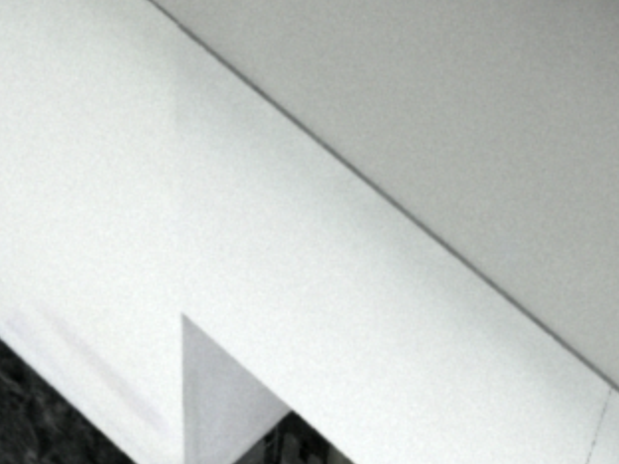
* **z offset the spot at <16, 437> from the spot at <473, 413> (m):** 1.32
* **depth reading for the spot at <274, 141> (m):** 2.03
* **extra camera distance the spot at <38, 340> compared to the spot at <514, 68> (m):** 1.19
